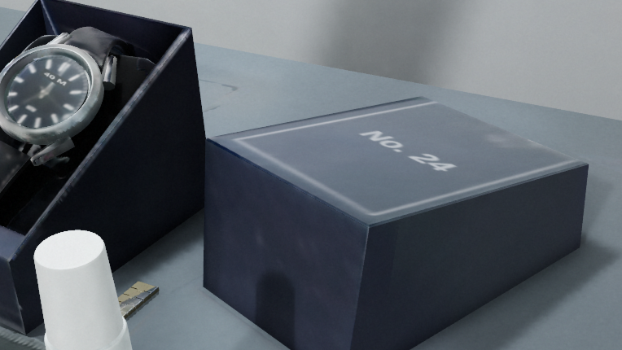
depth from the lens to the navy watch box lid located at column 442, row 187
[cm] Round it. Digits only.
45
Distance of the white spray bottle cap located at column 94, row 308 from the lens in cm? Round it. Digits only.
33
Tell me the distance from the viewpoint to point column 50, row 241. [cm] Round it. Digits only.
33
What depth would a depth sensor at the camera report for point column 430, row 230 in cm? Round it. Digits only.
43
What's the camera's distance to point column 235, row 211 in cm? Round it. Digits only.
47
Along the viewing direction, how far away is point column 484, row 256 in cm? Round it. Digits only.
46
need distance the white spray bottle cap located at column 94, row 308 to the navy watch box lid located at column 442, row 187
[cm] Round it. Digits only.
16
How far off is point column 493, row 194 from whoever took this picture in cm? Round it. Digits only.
45
